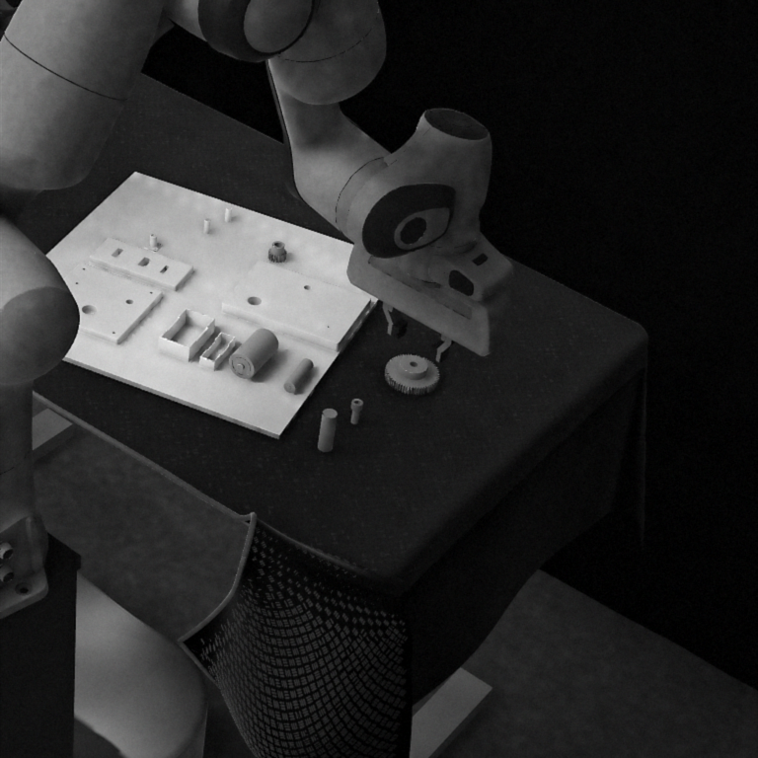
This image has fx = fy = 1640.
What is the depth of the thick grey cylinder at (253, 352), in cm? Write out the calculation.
Actual size ≈ 6.6 cm
Edges: (233, 373), (273, 333)
Size in the image = √((273 - 233)² + (373 - 333)²) = 57 px
Distance from the camera = focal length × actual size / size in the image = 1640 × 6.6 / 57 = 189.9 cm
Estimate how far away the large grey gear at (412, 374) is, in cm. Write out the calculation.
Actual size ≈ 6.3 cm
Edges: (384, 374), (439, 374)
Size in the image = 439 - 384 = 55 px
Distance from the camera = focal length × actual size / size in the image = 1640 × 6.3 / 55 = 187.9 cm
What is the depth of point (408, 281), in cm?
181.5
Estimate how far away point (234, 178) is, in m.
2.182
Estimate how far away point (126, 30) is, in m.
1.286
